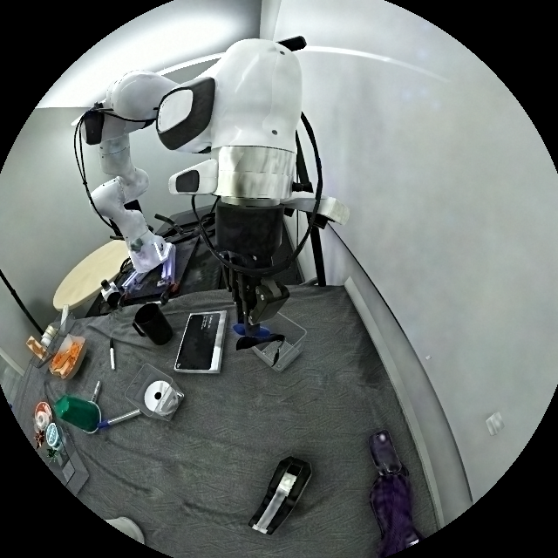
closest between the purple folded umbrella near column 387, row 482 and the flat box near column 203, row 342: The purple folded umbrella
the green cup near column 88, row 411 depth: 0.28 m
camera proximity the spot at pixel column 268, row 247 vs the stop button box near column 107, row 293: The spot at pixel column 268, row 247
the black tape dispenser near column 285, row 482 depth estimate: 0.20 m
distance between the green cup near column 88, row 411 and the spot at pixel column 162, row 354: 0.29 m
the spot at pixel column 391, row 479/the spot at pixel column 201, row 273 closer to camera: The spot at pixel column 391, row 479
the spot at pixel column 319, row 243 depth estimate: 0.54 m
